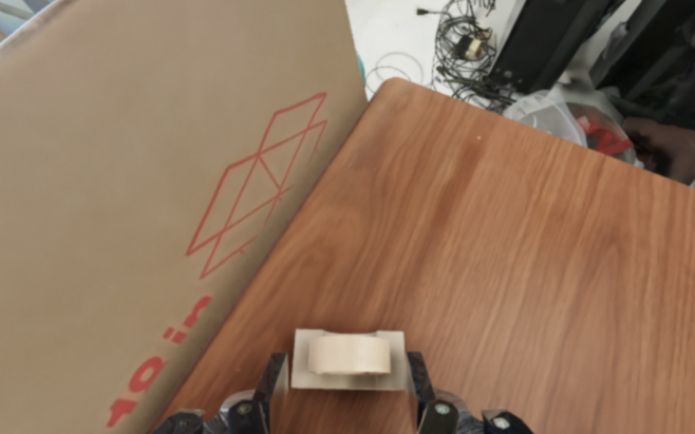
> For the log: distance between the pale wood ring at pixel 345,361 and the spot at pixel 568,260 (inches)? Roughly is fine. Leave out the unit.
7
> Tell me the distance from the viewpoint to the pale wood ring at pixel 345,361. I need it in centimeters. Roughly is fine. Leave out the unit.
16
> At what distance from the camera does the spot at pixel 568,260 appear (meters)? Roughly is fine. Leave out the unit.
0.25
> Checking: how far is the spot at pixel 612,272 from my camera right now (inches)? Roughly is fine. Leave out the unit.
10
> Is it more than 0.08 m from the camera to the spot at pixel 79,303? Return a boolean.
True
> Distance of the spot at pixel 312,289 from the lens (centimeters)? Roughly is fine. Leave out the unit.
24
